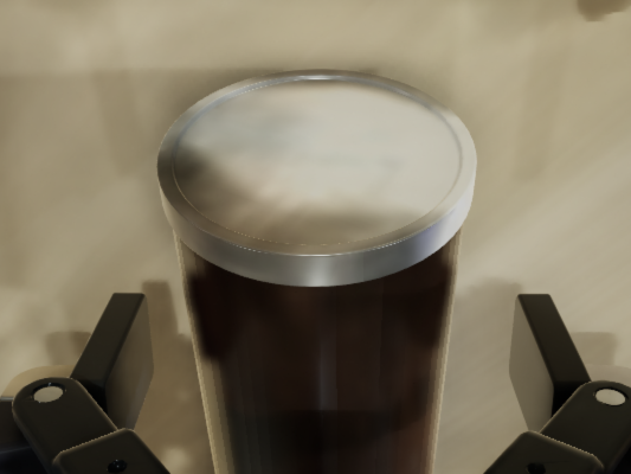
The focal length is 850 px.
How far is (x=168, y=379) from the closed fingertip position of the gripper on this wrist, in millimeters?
64

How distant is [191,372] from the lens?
0.771ft

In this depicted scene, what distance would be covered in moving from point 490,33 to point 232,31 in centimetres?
5.1

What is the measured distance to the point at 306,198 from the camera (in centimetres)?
14.1

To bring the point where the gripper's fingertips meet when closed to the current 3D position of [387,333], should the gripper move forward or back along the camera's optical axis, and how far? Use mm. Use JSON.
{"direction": "back", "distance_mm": 51}

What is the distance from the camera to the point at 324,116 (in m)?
0.16

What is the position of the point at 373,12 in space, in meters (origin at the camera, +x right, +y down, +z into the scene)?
(0.011, -0.043, 0.163)

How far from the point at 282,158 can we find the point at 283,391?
4.2 centimetres

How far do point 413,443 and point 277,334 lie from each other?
49 mm

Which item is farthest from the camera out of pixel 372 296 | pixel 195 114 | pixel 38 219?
pixel 38 219

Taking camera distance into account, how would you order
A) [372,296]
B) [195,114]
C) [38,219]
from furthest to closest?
1. [38,219]
2. [195,114]
3. [372,296]

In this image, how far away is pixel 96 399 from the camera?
0.493 feet

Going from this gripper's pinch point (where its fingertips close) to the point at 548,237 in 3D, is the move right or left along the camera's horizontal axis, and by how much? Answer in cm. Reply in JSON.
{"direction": "right", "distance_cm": 5.2}

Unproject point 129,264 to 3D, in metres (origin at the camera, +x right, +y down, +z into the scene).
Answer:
(-0.046, 0.007, 0.209)

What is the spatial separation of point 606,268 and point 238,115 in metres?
0.10

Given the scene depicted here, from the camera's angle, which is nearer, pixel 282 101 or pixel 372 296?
pixel 372 296

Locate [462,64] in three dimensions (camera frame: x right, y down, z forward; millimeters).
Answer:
(30, -35, 170)

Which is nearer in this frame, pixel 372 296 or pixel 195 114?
pixel 372 296

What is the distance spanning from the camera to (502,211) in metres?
0.20

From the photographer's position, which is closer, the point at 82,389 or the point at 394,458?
the point at 82,389

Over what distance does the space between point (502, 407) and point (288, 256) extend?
0.442 ft

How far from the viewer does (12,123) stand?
18.2 centimetres

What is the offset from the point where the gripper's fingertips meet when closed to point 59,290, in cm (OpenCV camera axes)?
(-6.8, -0.4, 1.8)

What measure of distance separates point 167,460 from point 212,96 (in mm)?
140

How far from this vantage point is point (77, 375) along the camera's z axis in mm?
152

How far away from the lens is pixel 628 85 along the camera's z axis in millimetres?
172

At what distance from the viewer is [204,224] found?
135mm
